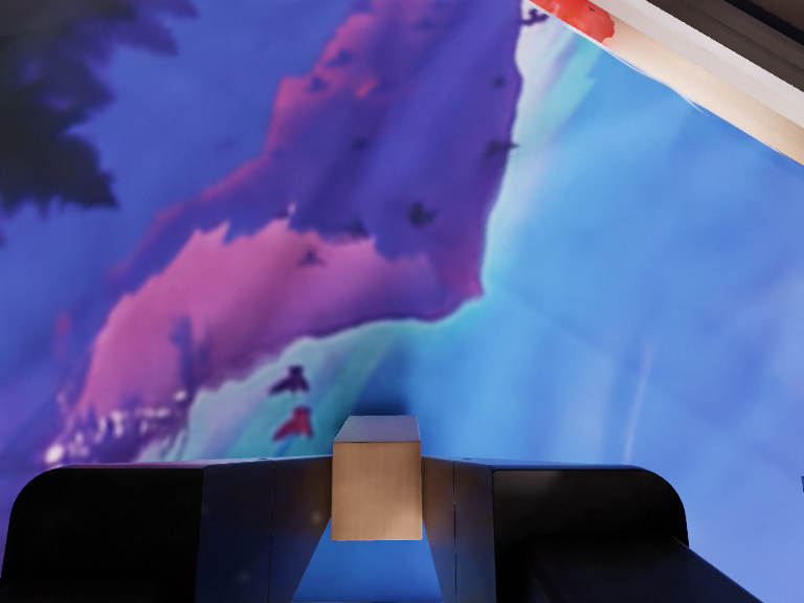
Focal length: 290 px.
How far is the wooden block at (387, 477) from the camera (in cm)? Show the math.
True span ≈ 2.9 cm
Edge pixels: (332, 477), (421, 477)
Span in pixels = 421 - 332 = 89 px
Distance from the camera = focal length · true span / span in pixels = 290 · 2.9 / 89 = 9.4 cm
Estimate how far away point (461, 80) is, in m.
0.151
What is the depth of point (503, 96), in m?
0.151
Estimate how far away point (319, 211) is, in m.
0.143
